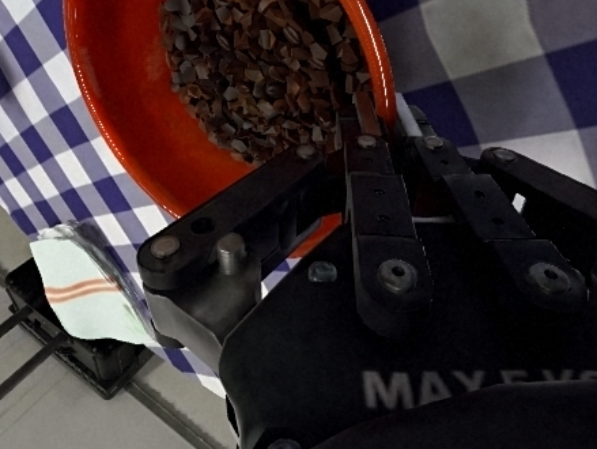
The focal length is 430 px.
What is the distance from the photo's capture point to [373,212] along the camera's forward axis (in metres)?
0.091

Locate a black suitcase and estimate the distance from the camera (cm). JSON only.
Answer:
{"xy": [29, 312], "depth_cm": 123.9}

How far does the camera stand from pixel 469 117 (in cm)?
21.2

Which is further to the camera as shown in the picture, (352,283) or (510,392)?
(352,283)

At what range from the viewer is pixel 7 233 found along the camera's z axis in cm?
169.2

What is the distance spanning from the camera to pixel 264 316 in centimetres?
7.9

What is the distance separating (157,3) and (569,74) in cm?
19.7

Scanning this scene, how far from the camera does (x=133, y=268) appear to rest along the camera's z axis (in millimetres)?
523

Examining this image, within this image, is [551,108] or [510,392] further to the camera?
[551,108]

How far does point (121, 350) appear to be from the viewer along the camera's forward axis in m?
1.267

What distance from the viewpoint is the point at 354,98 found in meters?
0.154

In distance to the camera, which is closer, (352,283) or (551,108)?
(352,283)

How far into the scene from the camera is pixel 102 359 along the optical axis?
122.2 cm

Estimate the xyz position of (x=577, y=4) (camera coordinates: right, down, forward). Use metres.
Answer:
(0.115, -0.093, 0.160)

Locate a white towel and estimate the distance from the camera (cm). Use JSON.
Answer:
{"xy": [86, 278], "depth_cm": 55.0}

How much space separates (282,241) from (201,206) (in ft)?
0.083

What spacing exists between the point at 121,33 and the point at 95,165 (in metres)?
0.262

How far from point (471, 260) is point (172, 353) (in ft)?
1.889

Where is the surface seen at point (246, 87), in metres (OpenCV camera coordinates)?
(-0.025, -0.070, 0.196)
